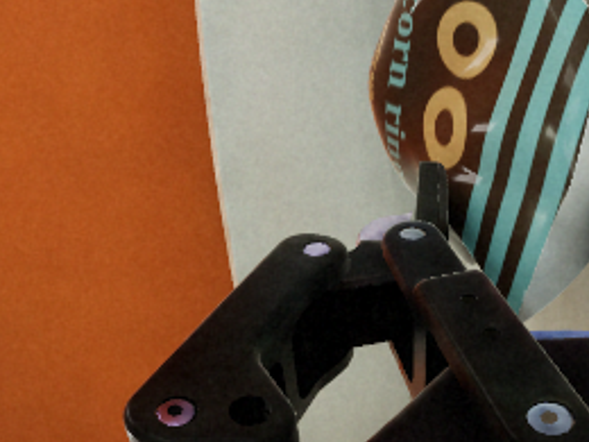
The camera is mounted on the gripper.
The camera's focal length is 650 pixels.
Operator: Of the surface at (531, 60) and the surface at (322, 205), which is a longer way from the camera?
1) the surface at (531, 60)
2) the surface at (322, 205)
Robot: 2) the surface at (322, 205)
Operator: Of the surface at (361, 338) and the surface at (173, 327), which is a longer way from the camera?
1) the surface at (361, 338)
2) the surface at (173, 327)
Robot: 2) the surface at (173, 327)
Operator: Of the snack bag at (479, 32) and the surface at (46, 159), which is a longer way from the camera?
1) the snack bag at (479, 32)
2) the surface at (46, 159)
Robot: 2) the surface at (46, 159)
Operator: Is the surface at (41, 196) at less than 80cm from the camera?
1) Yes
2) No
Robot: 1) Yes
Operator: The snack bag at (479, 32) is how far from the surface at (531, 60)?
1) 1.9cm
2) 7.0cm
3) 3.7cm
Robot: 1) 1.9cm
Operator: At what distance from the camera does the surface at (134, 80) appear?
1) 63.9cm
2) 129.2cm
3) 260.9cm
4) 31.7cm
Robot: 4) 31.7cm
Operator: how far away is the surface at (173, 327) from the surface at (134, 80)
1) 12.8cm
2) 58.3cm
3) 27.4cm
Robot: 1) 12.8cm
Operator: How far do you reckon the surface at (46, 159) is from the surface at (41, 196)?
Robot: 1.8cm
